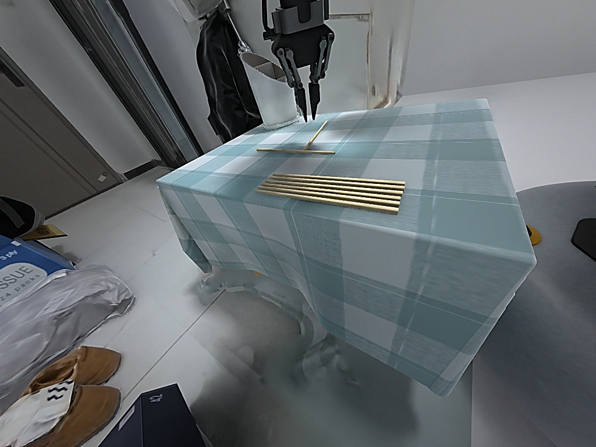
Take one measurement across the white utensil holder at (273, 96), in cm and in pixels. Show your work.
Actual size ≈ 20.5 cm
Edge pixels: (261, 56), (284, 127)
Size in pixels = √((284 − 261)² + (127 − 56)²) = 75 px
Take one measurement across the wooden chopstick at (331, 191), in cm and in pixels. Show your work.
Actual size ≈ 19.6 cm
Edge pixels: (260, 184), (400, 199)
Size in pixels = √((400 − 260)² + (199 − 184)²) = 141 px
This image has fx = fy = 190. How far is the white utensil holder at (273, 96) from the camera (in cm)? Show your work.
Depth = focal length × actual size / size in pixels = 190 × 20.5 / 75 = 51.9 cm
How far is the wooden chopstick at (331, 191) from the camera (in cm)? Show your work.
Depth = focal length × actual size / size in pixels = 190 × 19.6 / 141 = 26.4 cm
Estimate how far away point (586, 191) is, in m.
0.37
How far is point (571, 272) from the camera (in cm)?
27.2
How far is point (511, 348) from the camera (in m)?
0.29
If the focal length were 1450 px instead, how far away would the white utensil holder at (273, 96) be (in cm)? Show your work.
Depth = focal length × actual size / size in pixels = 1450 × 20.5 / 75 = 396.3 cm
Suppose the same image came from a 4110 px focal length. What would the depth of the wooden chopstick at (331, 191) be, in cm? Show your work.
Depth = focal length × actual size / size in pixels = 4110 × 19.6 / 141 = 571.3 cm
